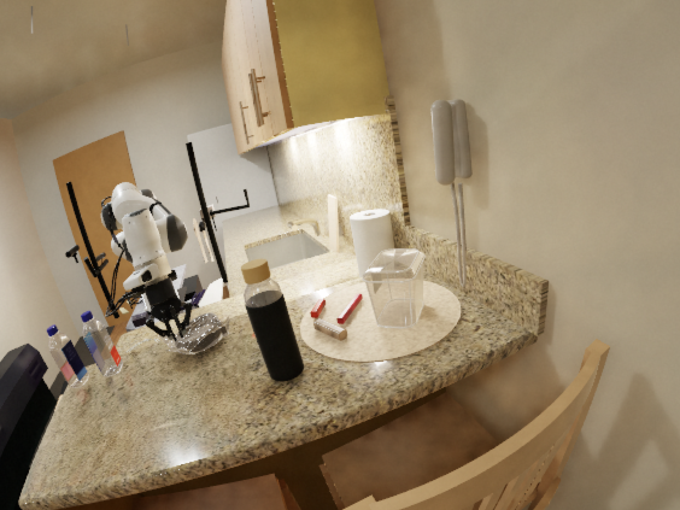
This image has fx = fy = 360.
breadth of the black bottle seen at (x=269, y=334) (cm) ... 7.0
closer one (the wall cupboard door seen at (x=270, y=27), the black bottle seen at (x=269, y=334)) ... black bottle
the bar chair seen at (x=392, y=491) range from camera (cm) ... 74.9
